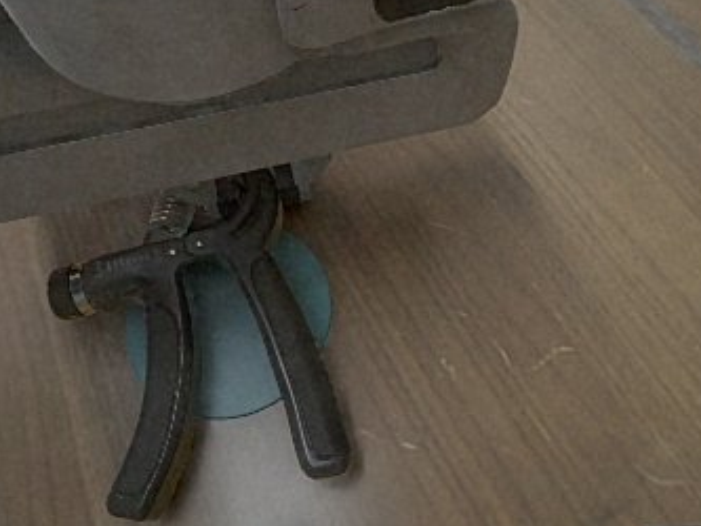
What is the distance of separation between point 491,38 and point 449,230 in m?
0.108

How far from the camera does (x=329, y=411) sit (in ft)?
0.668

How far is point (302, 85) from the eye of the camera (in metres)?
0.173

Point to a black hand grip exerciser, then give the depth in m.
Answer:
(165, 449), 0.200 m

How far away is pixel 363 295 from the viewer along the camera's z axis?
0.803 ft

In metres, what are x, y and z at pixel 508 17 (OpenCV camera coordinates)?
(0.047, -0.073, 0.154)

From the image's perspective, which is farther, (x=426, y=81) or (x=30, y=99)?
(x=426, y=81)

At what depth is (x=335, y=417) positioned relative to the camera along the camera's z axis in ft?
0.670

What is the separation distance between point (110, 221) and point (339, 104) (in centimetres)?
14.0

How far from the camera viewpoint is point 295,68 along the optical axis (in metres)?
0.166

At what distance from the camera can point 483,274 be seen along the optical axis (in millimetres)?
247

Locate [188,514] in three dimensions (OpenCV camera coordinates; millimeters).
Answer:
(-60, 92, 215)

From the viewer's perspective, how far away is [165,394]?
207mm

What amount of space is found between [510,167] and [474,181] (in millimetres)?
20

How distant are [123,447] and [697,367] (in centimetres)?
23.5

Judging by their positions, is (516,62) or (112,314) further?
(516,62)

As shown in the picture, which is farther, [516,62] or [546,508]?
[516,62]

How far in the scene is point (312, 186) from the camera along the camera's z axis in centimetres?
26.6
